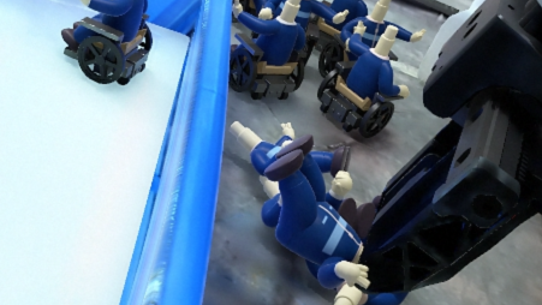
Q1. Determine whether pixel (481, 246) is positioned at a distance of less than 0.5 m from the camera. Return JSON.
A1. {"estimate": true}

Q2. How far is pixel (445, 219) from me, looking through this camera (meters)? Return JSON.
A2. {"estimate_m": 0.201}

Q3. What's the depth to the blue figurine at (301, 180) (meters)? Return JSON.
A3. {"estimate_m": 0.231}

Q4. Say the depth of pixel (382, 277). (in meters) Return JSON.
A4. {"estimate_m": 0.233}

Q5. Distance from the blue figurine at (301, 180) to pixel (445, 219) (meters)? Return JSON.
A5. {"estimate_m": 0.050}

Q6. Q: distance between pixel (153, 201) and pixel (481, 246) (meters)? Return JSON.
A6. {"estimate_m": 0.140}

Q7. Say the depth of pixel (320, 64). (in meters) Return JSON.
A7. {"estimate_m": 0.482}

